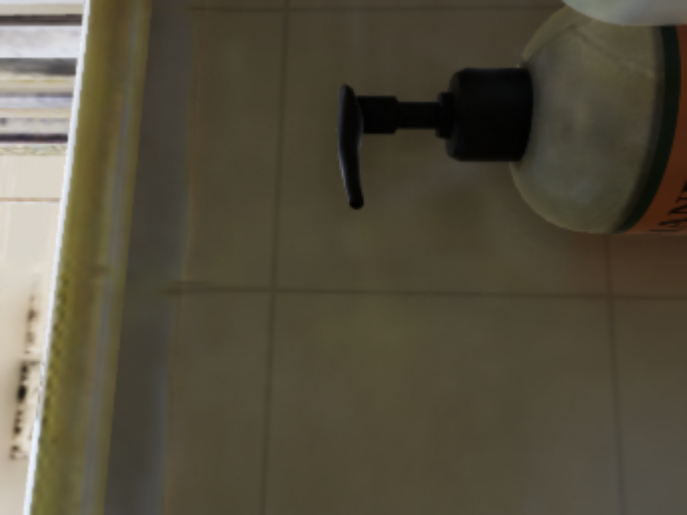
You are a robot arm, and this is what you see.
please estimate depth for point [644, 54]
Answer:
In this image, the depth of point [644, 54] is roughly 21.4 centimetres.
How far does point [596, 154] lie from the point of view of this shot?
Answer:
Looking through the camera, point [596, 154] is about 21.8 centimetres away.
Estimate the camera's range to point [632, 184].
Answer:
From the viewpoint of this photo, point [632, 184] is 22.1 centimetres away.
